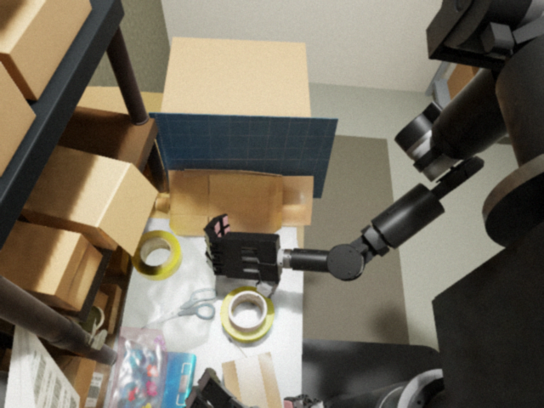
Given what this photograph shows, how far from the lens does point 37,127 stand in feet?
1.754

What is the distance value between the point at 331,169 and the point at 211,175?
3.977ft

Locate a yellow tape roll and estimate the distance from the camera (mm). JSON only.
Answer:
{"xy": [171, 240], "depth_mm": 1053}

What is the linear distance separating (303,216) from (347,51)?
1.482 metres

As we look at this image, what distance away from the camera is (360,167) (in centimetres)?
222.0

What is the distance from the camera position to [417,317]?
1.831 metres

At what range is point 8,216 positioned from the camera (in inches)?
19.55

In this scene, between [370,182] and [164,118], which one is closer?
[164,118]

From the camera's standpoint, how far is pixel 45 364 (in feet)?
2.191

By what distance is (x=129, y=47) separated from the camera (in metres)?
1.677

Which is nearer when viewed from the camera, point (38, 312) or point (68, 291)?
point (38, 312)

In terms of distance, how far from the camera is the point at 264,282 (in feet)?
3.136

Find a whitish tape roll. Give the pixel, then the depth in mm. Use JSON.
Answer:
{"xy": [240, 328], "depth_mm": 964}

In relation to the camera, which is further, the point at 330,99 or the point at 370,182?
the point at 330,99

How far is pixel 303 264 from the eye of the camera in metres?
0.895

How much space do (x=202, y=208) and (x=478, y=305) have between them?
2.699 ft

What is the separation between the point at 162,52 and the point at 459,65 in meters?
1.642

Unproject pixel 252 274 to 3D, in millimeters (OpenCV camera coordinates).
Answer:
(-45, 167, 950)

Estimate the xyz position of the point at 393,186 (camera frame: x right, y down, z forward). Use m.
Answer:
(0.656, -0.094, 2.173)
